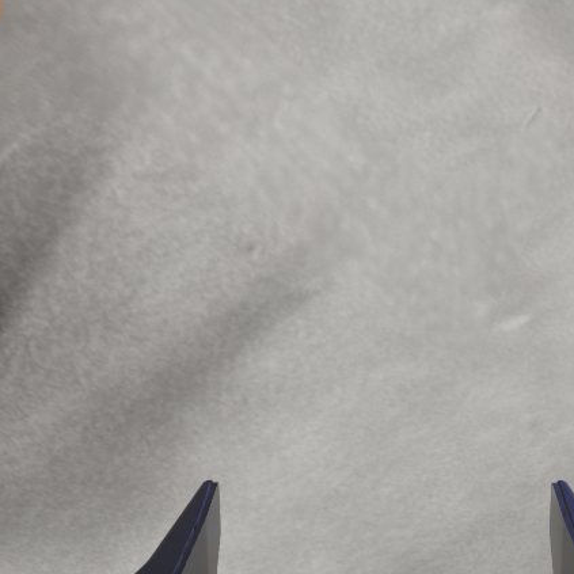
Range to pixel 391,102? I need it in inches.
10.6 in

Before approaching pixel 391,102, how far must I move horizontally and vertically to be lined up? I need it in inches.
0.1 in right; 2.7 in up

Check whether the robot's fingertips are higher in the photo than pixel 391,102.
no

